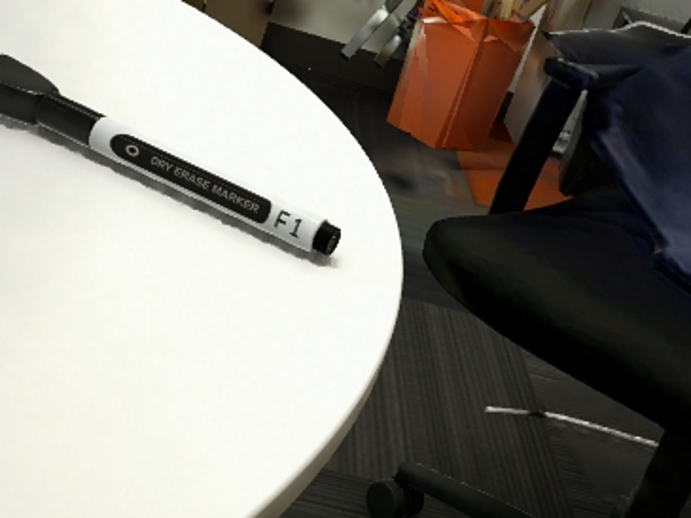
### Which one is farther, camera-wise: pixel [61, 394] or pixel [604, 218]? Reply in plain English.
Of pixel [61, 394] and pixel [604, 218], the camera is farther from pixel [604, 218].

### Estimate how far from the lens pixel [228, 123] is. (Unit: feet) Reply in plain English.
The camera's distance to pixel [228, 123] comes out to 1.3 feet.

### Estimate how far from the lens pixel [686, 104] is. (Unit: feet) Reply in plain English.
The z-distance from the camera to pixel [686, 104] is 4.1 feet.

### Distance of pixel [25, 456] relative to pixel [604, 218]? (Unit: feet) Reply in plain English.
Between pixel [604, 218] and pixel [25, 456], the distance is 3.7 feet.

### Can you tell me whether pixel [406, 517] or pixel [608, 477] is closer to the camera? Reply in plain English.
Between pixel [406, 517] and pixel [608, 477], the one closer to the camera is pixel [406, 517].

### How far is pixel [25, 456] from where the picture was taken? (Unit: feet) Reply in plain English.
From the viewpoint of this photo, pixel [25, 456] is 0.7 feet away.

